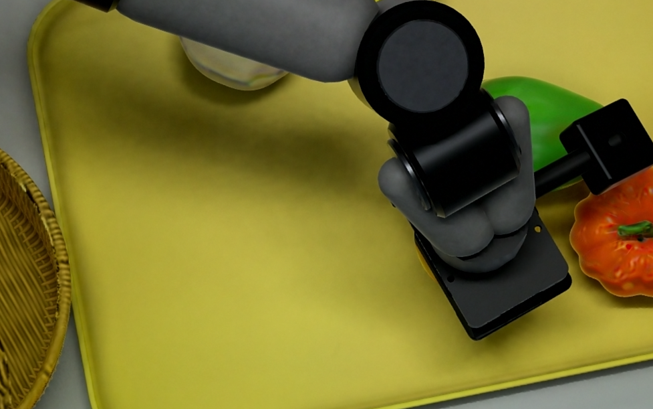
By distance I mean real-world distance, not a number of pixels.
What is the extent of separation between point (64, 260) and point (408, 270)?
8.59 inches

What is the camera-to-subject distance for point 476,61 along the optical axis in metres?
1.044

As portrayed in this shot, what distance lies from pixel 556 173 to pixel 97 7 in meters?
0.289

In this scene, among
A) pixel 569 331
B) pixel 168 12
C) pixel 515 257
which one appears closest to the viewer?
pixel 168 12

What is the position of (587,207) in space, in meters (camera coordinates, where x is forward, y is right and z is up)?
(1.270, 0.156, -0.002)

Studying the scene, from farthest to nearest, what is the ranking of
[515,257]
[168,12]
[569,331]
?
[569,331] → [515,257] → [168,12]

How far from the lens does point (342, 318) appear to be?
1.315m

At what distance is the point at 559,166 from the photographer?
3.864 ft

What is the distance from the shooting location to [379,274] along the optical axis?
1.318 meters

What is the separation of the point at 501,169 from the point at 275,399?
0.290 m

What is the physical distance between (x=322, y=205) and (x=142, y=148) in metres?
0.120

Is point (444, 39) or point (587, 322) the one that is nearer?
point (444, 39)

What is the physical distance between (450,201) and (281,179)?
0.263m

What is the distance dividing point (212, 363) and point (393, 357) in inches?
4.43

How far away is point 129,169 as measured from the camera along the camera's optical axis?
1.336m

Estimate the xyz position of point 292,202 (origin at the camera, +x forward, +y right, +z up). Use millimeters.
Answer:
(1328, -21, 1)

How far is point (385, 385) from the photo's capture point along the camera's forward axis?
4.289ft

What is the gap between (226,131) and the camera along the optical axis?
1337mm

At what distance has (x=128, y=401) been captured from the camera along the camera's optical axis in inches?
51.68

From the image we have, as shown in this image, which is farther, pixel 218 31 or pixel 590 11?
pixel 590 11

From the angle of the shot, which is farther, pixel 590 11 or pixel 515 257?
pixel 590 11

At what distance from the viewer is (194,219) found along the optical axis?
4.359ft

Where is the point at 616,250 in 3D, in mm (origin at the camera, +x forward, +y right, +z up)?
(1257, 172, -27)
